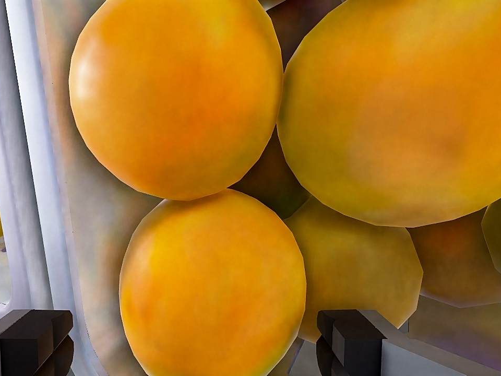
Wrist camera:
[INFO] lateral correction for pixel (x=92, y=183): Left
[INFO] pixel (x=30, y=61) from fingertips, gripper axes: 1.9 in to the left, 3.0 in up, 0.3 in forward
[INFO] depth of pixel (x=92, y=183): 4.1 in
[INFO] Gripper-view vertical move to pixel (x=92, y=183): Up
